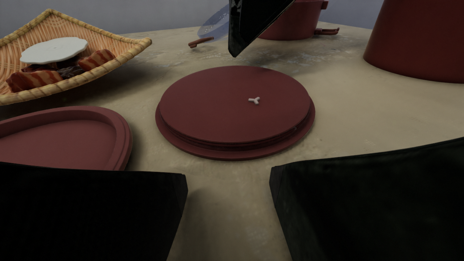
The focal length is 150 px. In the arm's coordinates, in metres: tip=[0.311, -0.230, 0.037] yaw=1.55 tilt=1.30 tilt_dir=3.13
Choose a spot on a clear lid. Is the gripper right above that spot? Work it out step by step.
Clear lid: pixel (219, 24)
Going straight down, the gripper lands at: (230, 183)
Error right in the picture ≈ -0.028 m
Error up in the picture ≈ 0.387 m
Picture right, in the arm's axes = (cos(yaw), sin(yaw)) = (cos(1.55), sin(1.55)) = (0.021, 1.000)
Picture up, in the arm's axes = (-sin(yaw), cos(yaw)) = (-1.000, 0.021)
Move = error right × picture right + error up × picture up = -0.028 × (0.021, 1.000) + 0.387 × (-1.000, 0.021) = (-0.388, -0.020) m
Goal = tip + move = (0.311, -0.230) + (-0.388, -0.020) = (-0.077, -0.250) m
Distance to move = √((-0.388)² + (-0.020)²) = 0.389 m
Lined up (within 0.02 m)? 0.389 ≥ 0.02, so no
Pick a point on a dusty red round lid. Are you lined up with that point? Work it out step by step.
Dusty red round lid: pixel (253, 120)
Going straight down, the gripper lands at: (230, 183)
Error right in the picture ≈ 0.016 m
Error up in the picture ≈ 0.040 m
Picture right, in the arm's axes = (cos(yaw), sin(yaw)) = (cos(1.55), sin(1.55)) = (0.021, 1.000)
Picture up, in the arm's axes = (-sin(yaw), cos(yaw)) = (-1.000, 0.021)
Move = error right × picture right + error up × picture up = 0.016 × (0.021, 1.000) + 0.040 × (-1.000, 0.021) = (-0.040, 0.017) m
Goal = tip + move = (0.311, -0.230) + (-0.040, 0.017) = (0.271, -0.213) m
Distance to move = √((-0.040)² + 0.017²) = 0.043 m
Lined up (within 0.02 m)? 0.043 ≥ 0.02, so no
